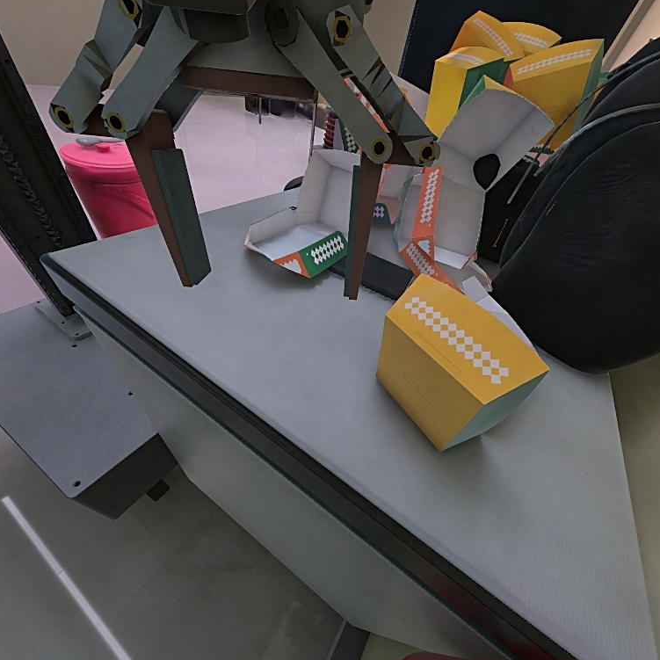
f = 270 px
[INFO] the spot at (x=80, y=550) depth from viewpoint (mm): 751
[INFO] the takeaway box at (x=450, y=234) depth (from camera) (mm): 400
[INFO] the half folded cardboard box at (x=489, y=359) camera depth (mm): 159
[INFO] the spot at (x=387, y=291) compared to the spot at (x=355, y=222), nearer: spot at (x=355, y=222)
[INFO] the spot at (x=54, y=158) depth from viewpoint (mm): 597
